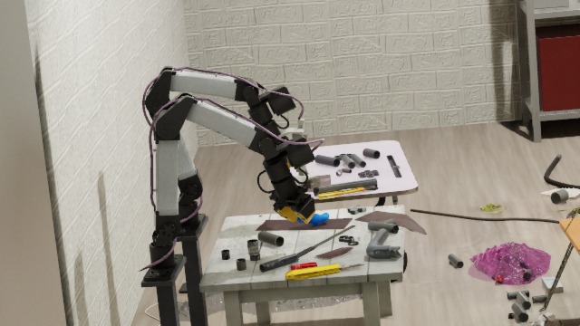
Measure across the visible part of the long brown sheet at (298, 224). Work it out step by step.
True size ~ 25.0 cm
Opposite edges: (261, 225), (347, 223)
Apparent size = sqrt((347 - 261)**2 + (225 - 223)**2) = 86 px
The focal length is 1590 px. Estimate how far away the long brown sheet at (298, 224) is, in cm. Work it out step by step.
Depth = focal length * true size / apparent size = 1590 * 25.0 / 86 = 462.2 cm
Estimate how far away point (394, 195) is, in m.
4.85
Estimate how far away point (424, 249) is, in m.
5.17
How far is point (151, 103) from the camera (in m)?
4.34
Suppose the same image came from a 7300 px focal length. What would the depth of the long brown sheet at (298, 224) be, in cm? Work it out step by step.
Depth = focal length * true size / apparent size = 7300 * 25.0 / 86 = 2122.1 cm
